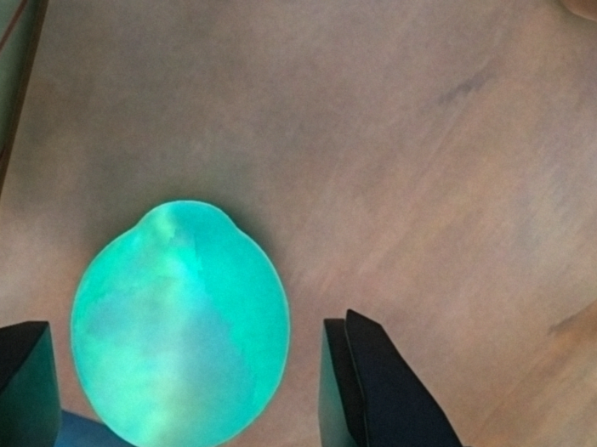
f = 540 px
Operator: How far left or right should I steer the arm to line up with the spot at (126, 2)? Tell me briefly.
Robot: Should be 0.014m left.
Operator: Is my end effector aligned on the spot at (378, 34) inside 0.033m? Return a boolean.
Robot: false
Operator: What is the up/down distance the TCP must travel in the tool frame to align with the spot at (126, 2)? Tell me briefly.
Robot: Moving 0.064m up aligns it.
